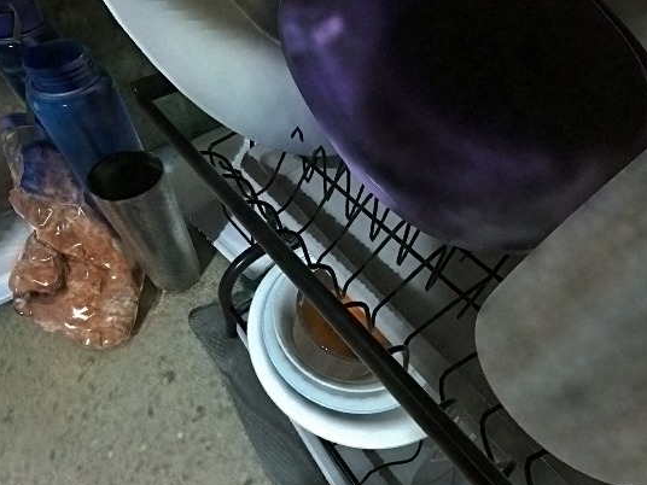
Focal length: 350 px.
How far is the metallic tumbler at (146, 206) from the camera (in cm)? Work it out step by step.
True size ≈ 18.8 cm
Endpoints: (112, 158), (196, 277)
Size in the image = √((196 - 112)² + (277 - 158)²) = 146 px
Distance from the camera = focal length · true size / size in the image = 350 · 18.8 / 146 = 45.1 cm
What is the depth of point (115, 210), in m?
0.35
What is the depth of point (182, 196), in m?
0.60
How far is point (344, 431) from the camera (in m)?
0.29
